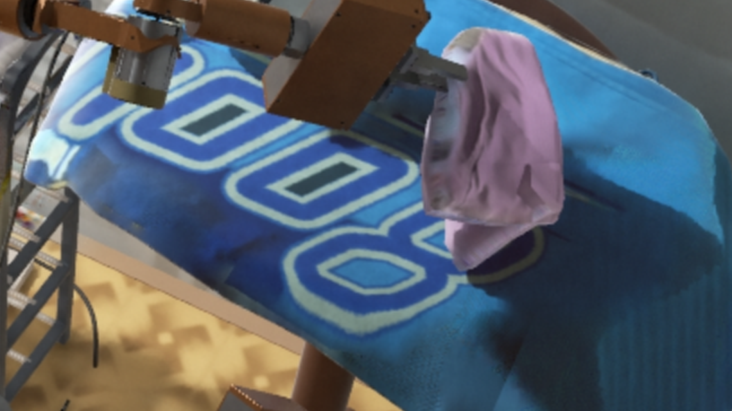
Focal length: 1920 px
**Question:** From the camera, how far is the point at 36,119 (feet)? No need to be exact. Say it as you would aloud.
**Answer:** seven feet

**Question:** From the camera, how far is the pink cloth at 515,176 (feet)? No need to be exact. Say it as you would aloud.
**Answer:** six feet

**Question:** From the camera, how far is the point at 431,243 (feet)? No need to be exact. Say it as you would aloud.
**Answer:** six feet

